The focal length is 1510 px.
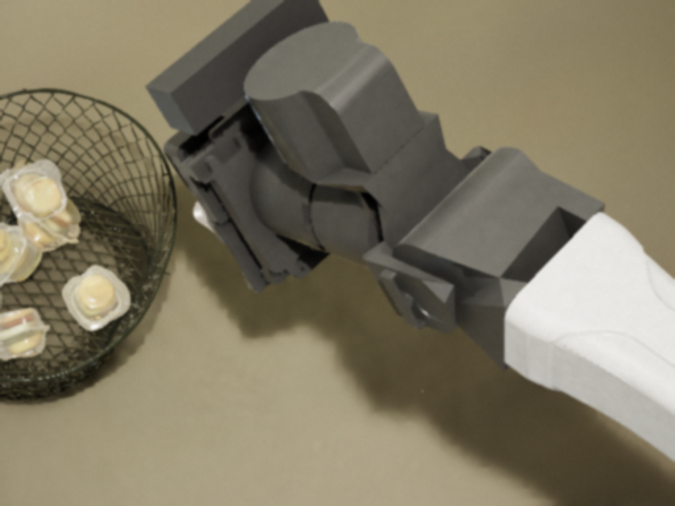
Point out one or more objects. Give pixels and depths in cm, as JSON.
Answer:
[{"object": "black mesh bin", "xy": [148, 273], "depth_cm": 104.2}]

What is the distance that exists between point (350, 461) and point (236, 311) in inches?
5.16

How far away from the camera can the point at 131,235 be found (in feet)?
3.46

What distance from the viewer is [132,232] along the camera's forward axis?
105.5 cm

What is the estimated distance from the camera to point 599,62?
3.734 feet

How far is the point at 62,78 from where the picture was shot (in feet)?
3.63

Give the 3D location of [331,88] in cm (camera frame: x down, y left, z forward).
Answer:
(-7.0, 0.3, 64.2)

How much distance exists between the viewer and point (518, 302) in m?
0.62

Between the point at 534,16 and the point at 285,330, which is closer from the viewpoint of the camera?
the point at 285,330

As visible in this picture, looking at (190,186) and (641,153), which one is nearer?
(190,186)

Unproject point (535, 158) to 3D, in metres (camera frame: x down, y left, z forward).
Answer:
(-0.069, -0.145, 1.102)

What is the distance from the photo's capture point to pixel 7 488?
3.218 ft

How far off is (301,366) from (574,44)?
333mm

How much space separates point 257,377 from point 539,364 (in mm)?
415

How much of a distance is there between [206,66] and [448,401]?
0.40m

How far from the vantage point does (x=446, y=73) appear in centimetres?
112.6

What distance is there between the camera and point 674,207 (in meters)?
1.09
